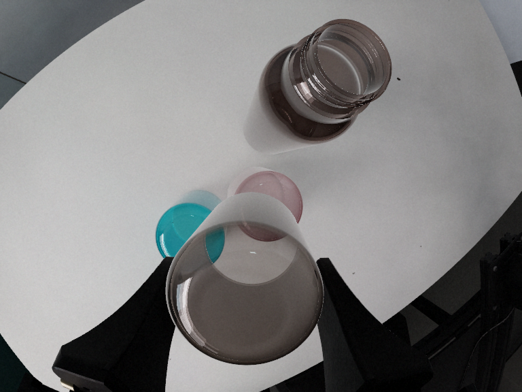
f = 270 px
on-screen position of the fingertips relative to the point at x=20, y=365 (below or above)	Above.
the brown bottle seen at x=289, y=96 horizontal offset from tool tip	2.1 cm right.
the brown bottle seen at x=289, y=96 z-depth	12.8 cm.
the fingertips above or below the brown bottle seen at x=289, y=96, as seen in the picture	Below.
